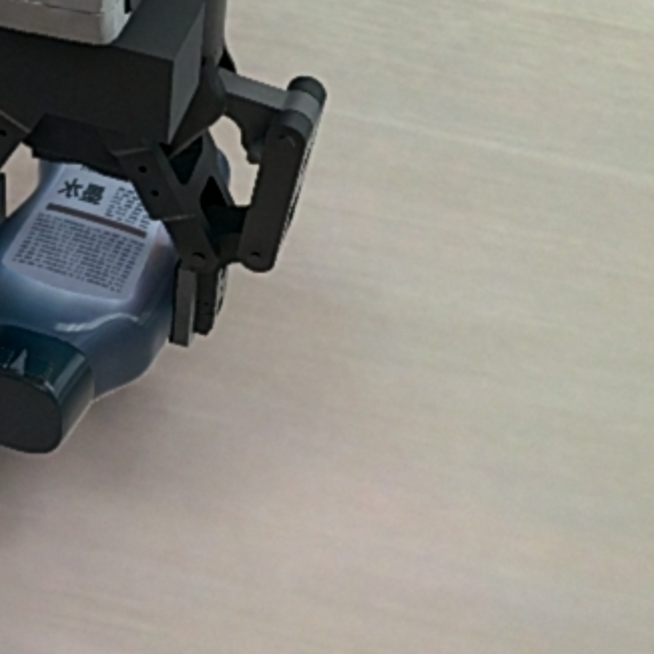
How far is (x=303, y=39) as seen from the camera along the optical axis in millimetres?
746

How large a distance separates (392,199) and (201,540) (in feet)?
0.610

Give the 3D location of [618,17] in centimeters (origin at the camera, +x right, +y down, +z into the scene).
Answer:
(13.0, -13.8, 78.6)

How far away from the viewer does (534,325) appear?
643mm

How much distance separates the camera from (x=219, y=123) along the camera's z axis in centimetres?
70.1

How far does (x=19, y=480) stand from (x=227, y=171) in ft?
0.423

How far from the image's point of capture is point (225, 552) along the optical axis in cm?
55.3

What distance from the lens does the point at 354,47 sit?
2.450 ft

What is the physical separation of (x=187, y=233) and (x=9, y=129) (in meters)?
0.062

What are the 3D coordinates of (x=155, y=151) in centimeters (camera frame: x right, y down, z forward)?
(-5.0, -5.1, 50.5)

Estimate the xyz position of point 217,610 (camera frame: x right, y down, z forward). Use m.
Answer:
(-0.034, 0.089, 0.537)

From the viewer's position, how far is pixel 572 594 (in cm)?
55.9

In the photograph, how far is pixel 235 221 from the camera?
1.760 feet

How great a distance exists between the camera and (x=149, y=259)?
55.4cm

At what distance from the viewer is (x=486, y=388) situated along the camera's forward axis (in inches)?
24.33
